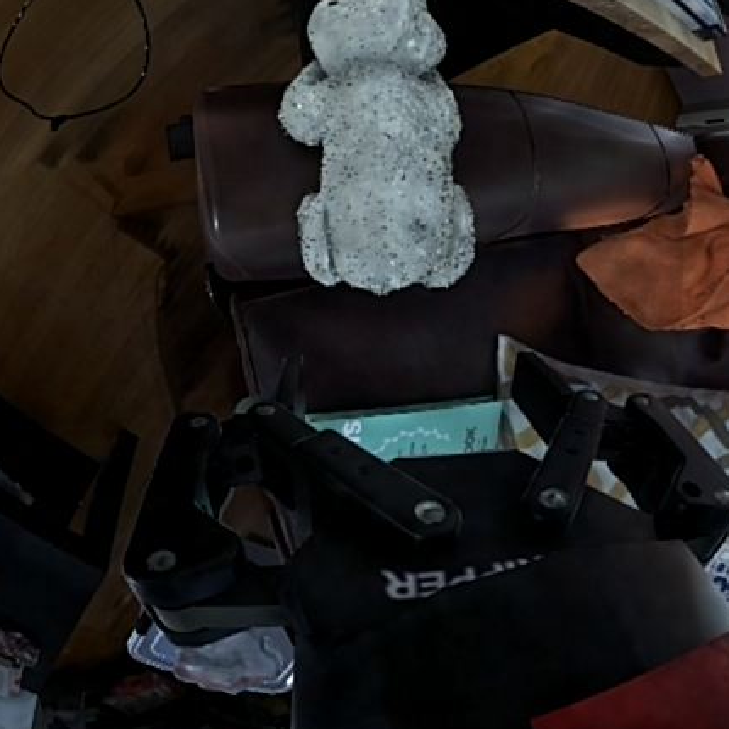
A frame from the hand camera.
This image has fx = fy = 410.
side-to-side offset of the white stuffed toy @ (365, 50) from fingertips
(in cm) -> left 1.6
How much do the fingers need to go left or right to get in line with the spot at (236, 158), in cm? -> left 8.6
Are your fingers closer to the spot at (441, 321) or the spot at (663, 39)? -> spot at (441, 321)
How far forward must the end effector still travel before its fingertips come level with the white stuffed toy @ (365, 50), in cm? -> 4.6
In the picture from the camera on the wrist, what's the up/down difference between the spot at (236, 158) and the gripper's direction line, in cm? -> up 8.6
Measured only along the gripper's pointing direction, how far away from the fingertips is the spot at (236, 158), in cm? -> 7.9
Looking at the wrist feed, should the fingers be moved up or down to point at the white stuffed toy @ (365, 50)? -> up
